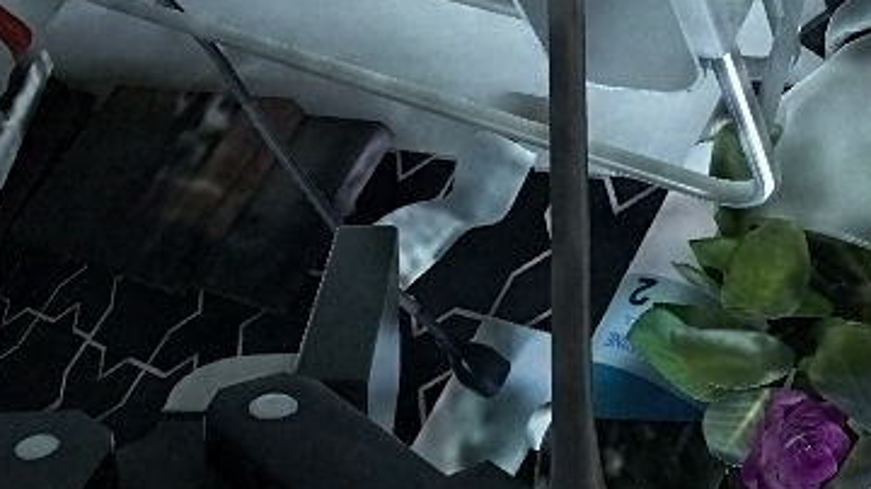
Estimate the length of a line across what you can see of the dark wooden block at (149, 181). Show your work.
True size ≈ 16.6 cm
Opposite edges: (94, 265), (209, 92)
Apparent size = √((209 - 94)² + (265 - 92)²) = 208 px
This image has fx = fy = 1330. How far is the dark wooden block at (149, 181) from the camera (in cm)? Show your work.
Depth = focal length × true size / apparent size = 1330 × 16.6 / 208 = 106.1 cm
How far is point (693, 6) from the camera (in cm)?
31.3
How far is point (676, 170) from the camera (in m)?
0.416
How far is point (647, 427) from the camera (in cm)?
52.7
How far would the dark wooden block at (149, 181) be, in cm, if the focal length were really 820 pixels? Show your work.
Depth = focal length × true size / apparent size = 820 × 16.6 / 208 = 65.4 cm
